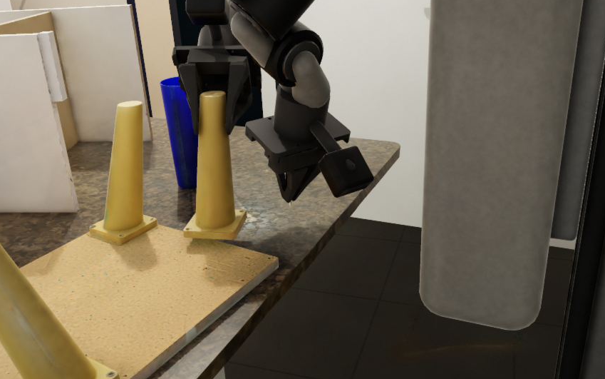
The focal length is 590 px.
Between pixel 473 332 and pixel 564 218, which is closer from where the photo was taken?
pixel 564 218

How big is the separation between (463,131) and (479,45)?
59mm

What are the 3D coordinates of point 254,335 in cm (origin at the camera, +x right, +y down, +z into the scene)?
(-16.5, 49.6, 198.8)

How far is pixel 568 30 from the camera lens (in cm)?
36.6

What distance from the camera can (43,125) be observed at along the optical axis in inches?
29.94

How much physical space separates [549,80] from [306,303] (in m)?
1.84

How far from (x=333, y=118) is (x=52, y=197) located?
16.33 inches

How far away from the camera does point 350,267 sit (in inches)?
93.17

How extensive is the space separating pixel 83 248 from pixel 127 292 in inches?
4.93

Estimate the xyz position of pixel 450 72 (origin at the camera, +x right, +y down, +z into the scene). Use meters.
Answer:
(0.099, -0.078, 0.397)

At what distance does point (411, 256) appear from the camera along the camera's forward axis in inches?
95.43

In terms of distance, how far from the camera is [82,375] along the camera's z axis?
17.56 inches

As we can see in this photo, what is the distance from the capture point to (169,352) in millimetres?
513

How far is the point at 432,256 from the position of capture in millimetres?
458

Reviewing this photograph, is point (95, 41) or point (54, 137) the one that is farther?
point (95, 41)

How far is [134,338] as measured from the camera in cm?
52.3
